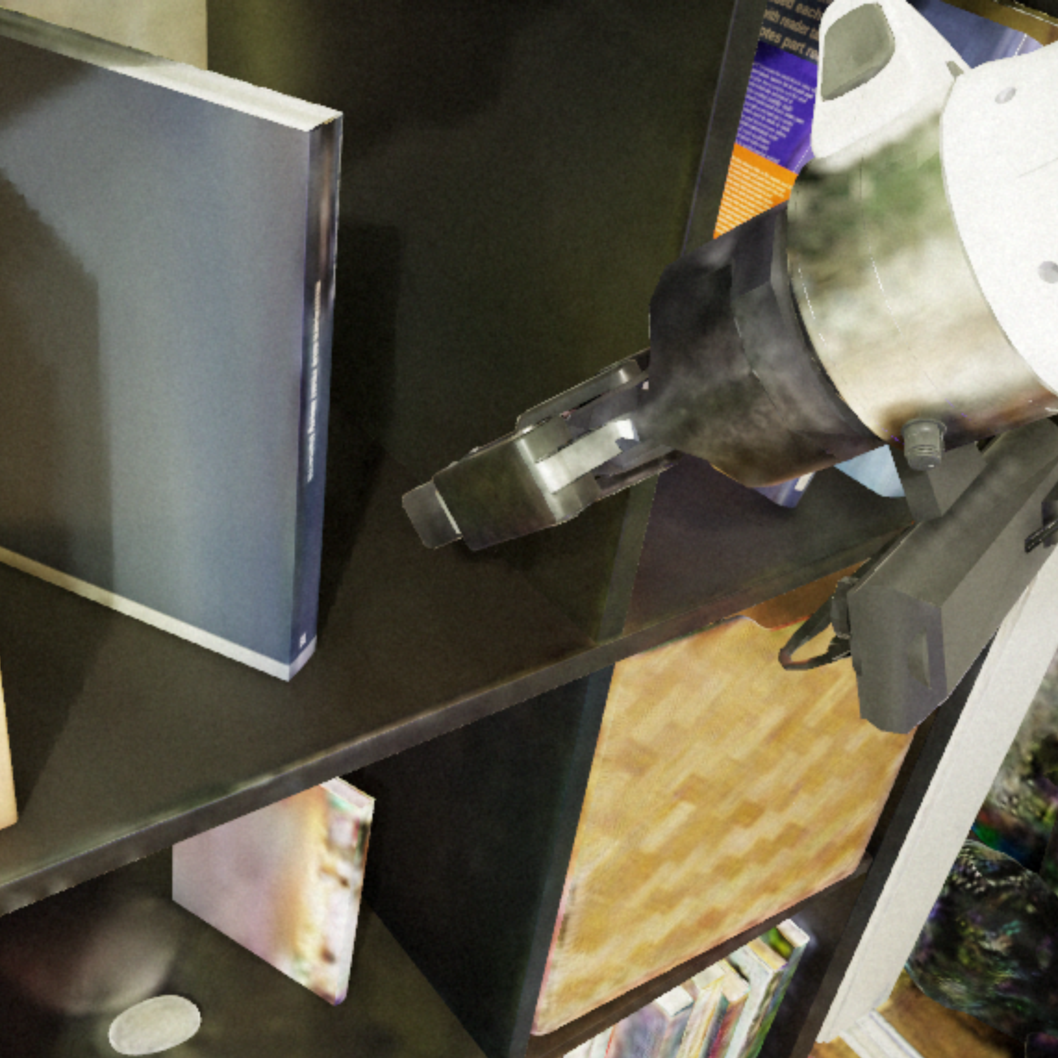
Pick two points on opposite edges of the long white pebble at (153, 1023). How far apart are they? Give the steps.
Actual span ≈ 3.3 cm
Edge pixels: (145, 1000), (162, 1050)
Span in pixels = √((162 − 145)² + (1050 − 1000)²) = 53 px
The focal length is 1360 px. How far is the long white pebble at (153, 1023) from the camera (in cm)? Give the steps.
Distance from the camera = focal length × actual span ÷ span in pixels = 1360 × 3.3 ÷ 53 = 84.7 cm
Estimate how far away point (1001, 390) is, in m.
0.330
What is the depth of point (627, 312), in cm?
54.4
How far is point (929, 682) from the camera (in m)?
0.353
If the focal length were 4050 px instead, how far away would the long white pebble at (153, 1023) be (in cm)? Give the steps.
Distance from the camera = focal length × actual span ÷ span in pixels = 4050 × 3.3 ÷ 53 = 252.2 cm
